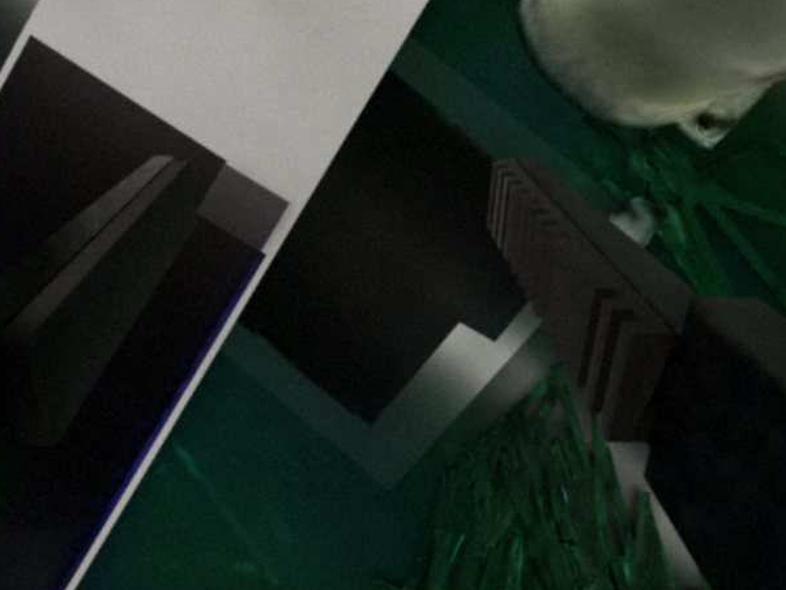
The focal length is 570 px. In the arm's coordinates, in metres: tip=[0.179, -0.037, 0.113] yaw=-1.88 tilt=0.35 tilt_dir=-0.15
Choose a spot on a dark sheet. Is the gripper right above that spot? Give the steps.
Dark sheet: pixel (406, 255)
Going straight down, the gripper lands at: (363, 192)
Offset right in the picture ~ 0.014 m
Offset up in the picture ~ -0.021 m
Picture right, in the arm's axes = (cos(yaw), sin(yaw)) = (cos(-1.88), sin(-1.88)) = (-0.304, -0.953)
Picture up, in the arm's axes = (-sin(yaw), cos(yaw)) = (0.953, -0.304)
Move = offset right * picture right + offset up * picture up = 0.014 * (-0.304, -0.953) + (-0.021) * (0.953, -0.304) = (-0.024, -0.007) m
New position = tip + move = (0.179, -0.037) + (-0.024, -0.007) = (0.155, -0.044) m
Distance to move = sqrt((-0.024)**2 + (-0.007)**2) = 0.025 m
Lined up (within 0.02 m)? 0.025 >= 0.02, so no
